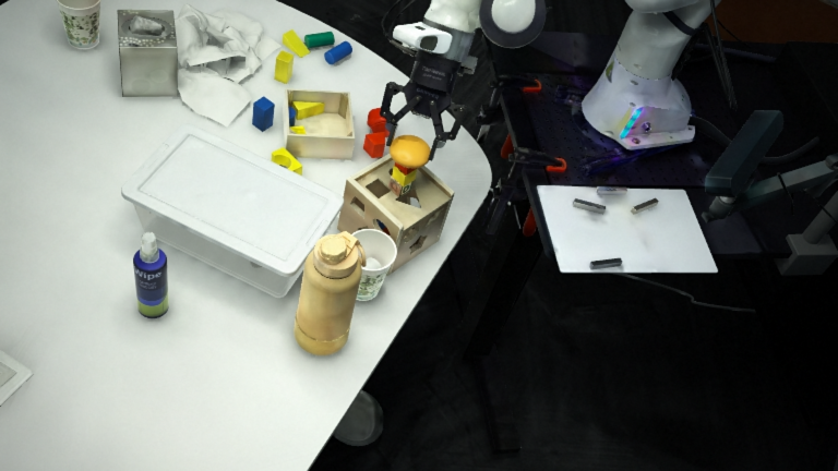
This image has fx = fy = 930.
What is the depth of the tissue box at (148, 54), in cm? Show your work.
Actual span ≈ 16.9 cm
Edge pixels: (146, 10), (150, 96)
Apparent span = √((150 - 146)² + (96 - 10)²) = 86 px
Depth = focal length × actual span / apparent span = 930 × 16.9 / 86 = 182.8 cm
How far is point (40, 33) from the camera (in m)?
1.911
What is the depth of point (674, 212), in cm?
172.5
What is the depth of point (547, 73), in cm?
191.4
